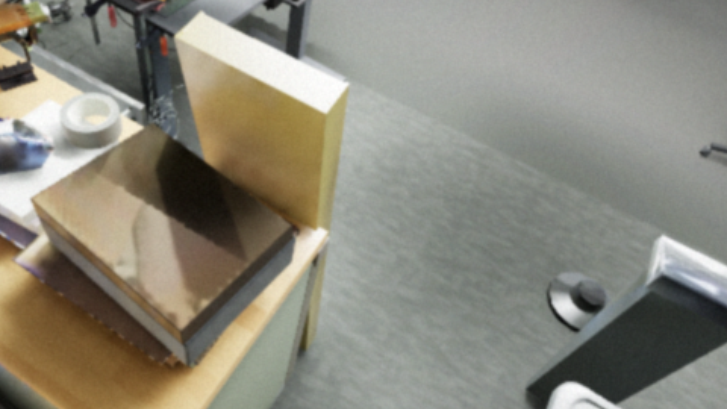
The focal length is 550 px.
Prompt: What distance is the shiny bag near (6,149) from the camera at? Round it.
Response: 37 inches.

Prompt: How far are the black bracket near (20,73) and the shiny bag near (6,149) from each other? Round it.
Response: 13 inches.

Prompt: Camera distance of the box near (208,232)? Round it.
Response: 33 inches.

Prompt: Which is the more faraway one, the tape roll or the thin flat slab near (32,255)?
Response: The tape roll.

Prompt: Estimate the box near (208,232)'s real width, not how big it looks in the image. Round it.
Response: 14 inches.

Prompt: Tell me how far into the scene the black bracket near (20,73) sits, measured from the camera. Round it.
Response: 47 inches.

